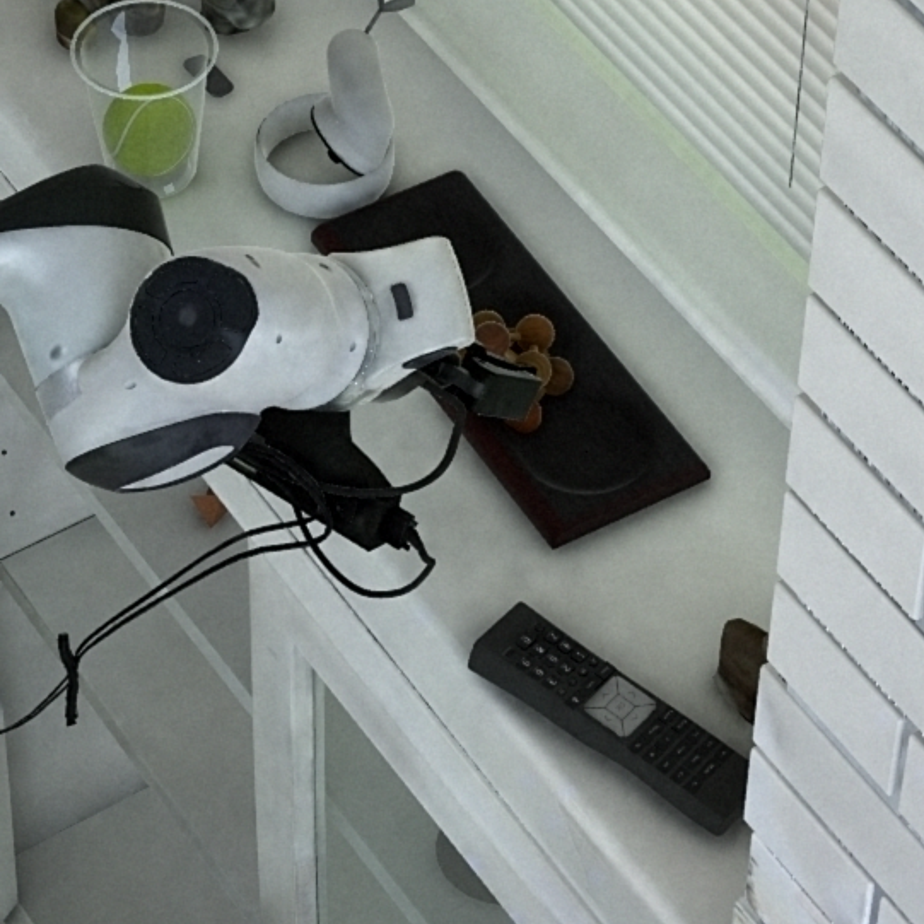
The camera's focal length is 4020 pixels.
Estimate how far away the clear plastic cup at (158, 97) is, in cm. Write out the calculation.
Actual span ≈ 7.6 cm
Endpoints: (87, 84), (202, 106)
Span in pixels = sqrt((202 - 87)^2 + (106 - 84)^2) = 117 px
Depth = focal length * actual span / span in pixels = 4020 * 7.6 / 117 = 261.1 cm
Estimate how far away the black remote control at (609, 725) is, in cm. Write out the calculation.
Actual span ≈ 4.7 cm
Endpoints: (594, 749), (638, 684)
Span in pixels = sqrt((638 - 594)^2 + (749 - 684)^2) = 78 px
Depth = focal length * actual span / span in pixels = 4020 * 4.7 / 78 = 242.2 cm
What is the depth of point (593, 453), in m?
2.502
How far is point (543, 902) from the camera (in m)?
2.437
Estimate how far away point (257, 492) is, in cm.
258.5
